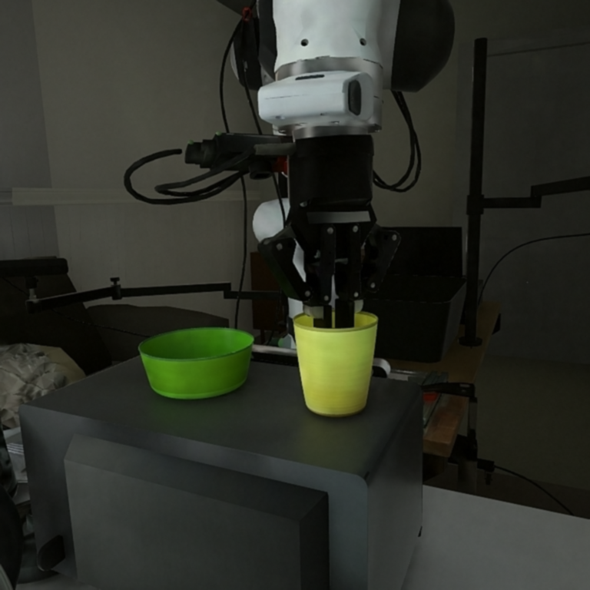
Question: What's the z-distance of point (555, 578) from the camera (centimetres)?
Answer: 53.0

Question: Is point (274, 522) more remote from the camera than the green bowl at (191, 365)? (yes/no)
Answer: no

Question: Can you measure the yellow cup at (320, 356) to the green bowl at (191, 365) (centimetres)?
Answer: 12.9

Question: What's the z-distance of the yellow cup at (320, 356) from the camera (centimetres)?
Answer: 43.3

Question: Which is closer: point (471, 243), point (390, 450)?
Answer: point (390, 450)

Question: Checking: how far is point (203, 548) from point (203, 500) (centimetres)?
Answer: 4.3

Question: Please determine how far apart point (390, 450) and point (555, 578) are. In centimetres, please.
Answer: 28.2

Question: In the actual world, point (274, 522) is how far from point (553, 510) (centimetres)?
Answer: 187.9

